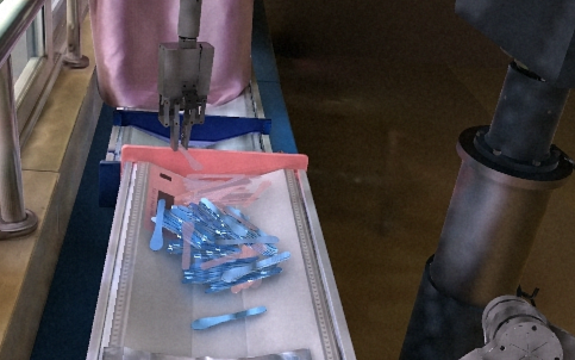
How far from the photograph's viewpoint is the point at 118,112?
1556 mm

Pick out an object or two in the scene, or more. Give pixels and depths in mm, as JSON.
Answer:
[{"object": "navy board", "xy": [200, 136], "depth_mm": 1616}]

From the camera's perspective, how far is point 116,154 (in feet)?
4.859

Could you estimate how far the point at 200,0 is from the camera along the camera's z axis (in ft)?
3.848

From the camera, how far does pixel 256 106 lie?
5.800ft

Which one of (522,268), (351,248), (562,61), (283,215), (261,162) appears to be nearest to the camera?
(562,61)

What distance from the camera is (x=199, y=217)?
1.197 meters

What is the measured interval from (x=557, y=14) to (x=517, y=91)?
0.526ft

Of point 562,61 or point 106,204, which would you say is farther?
point 106,204

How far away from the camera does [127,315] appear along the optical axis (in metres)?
0.987

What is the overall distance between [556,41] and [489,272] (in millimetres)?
382

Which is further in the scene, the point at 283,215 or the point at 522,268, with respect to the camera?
the point at 283,215

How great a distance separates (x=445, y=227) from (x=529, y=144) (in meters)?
0.192

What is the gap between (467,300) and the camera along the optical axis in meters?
1.020

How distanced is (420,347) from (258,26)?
5.800 ft

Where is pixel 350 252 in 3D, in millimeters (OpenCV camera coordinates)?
(231, 262, 2457)

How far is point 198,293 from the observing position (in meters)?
1.108

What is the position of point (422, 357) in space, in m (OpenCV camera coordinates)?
(0.219, 0.286, 1.102)
